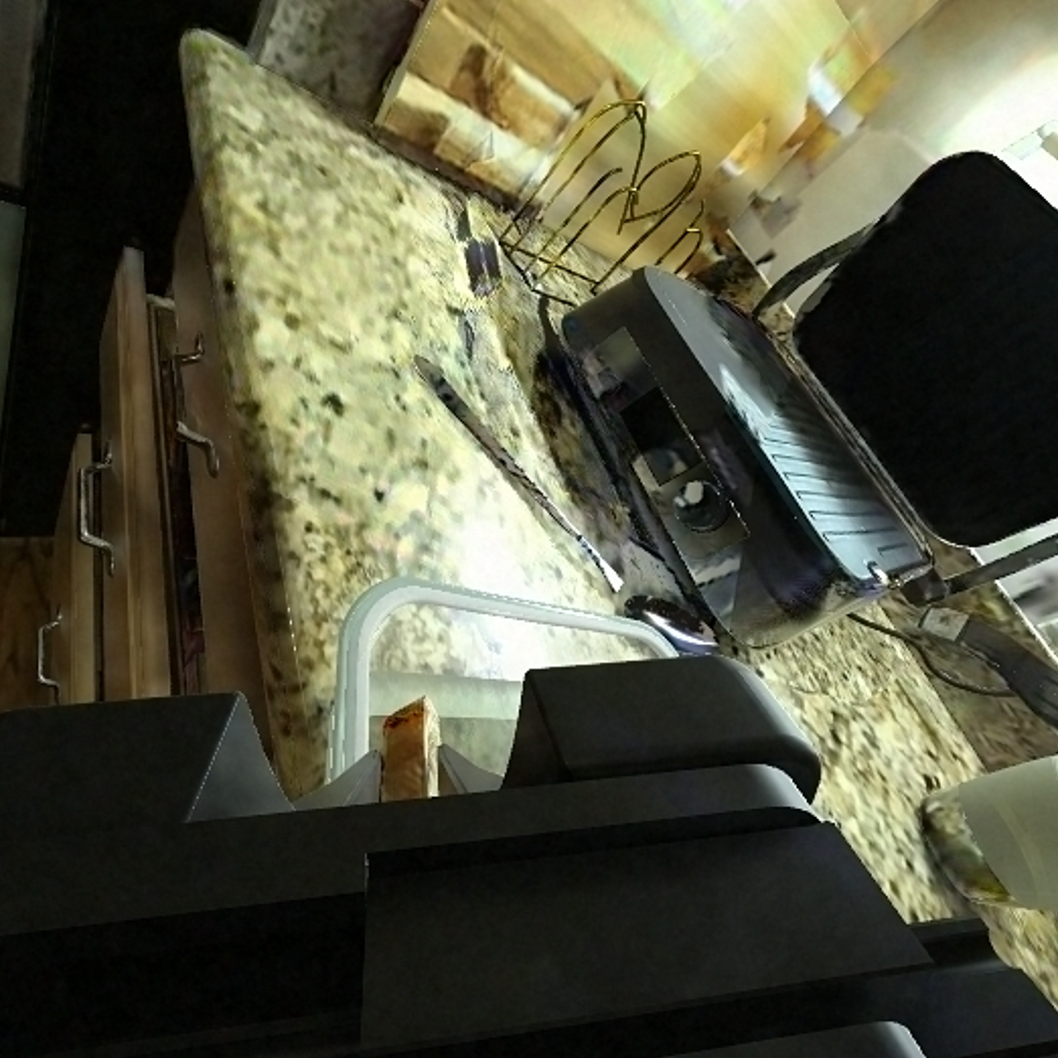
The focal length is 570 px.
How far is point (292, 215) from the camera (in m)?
0.367
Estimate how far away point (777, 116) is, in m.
0.634
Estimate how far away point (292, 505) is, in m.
0.248
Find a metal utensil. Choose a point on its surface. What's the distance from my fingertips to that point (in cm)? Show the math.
Where the fingertips would meet: at (409, 762), depth ≈ 14.5 cm
Metal utensil: at (428, 375), depth ≈ 35.1 cm
Ahead = object depth − fingertip depth = 35.1 − 14.5 = 20.6 cm
Right of the fingertips ≈ -1.2 cm
Down from the fingertips ≈ -13.2 cm
Straight-line distance = √(ahead² + right² + down²) = √(20.6² + (-1.2)² + (-13.2)²) = 24.5 cm
